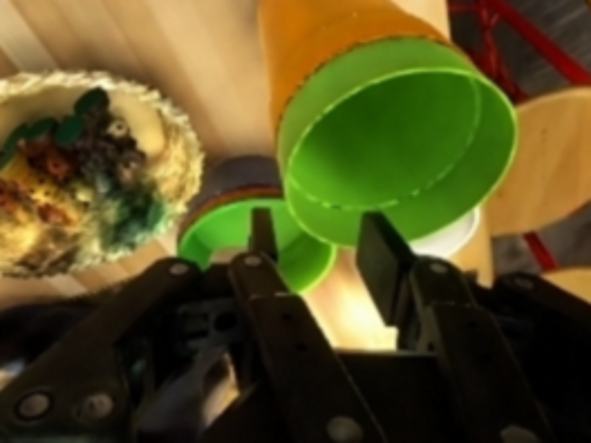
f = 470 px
[request] How much distance separates the camera from point (585, 130) (mm)?
[reply] It's 882 mm away.
[request] Quick one: depth of point (404, 399) (mm)?
[reply] The camera is 86 mm from point (404, 399).
[request] Looking at this photo, what's the depth of point (25, 117) (mm)?
[reply] Its depth is about 322 mm.
[request] How far into the scene is the green cup at (430, 151), counting from the camera (mm)?
[reply] 236 mm from the camera.
[request] Figure out whether the chessman at (90, 99) or point (166, 439) is nearer the camera.
[reply] The chessman at (90, 99), I think.
[request] For point (547, 168) and point (72, 155), how much farther from the camera is the first (mm)?
[reply] Approximately 607 mm.
[request] What is the distance between the camera and point (319, 376) (mm)?
[reply] The camera is 78 mm from point (319, 376).
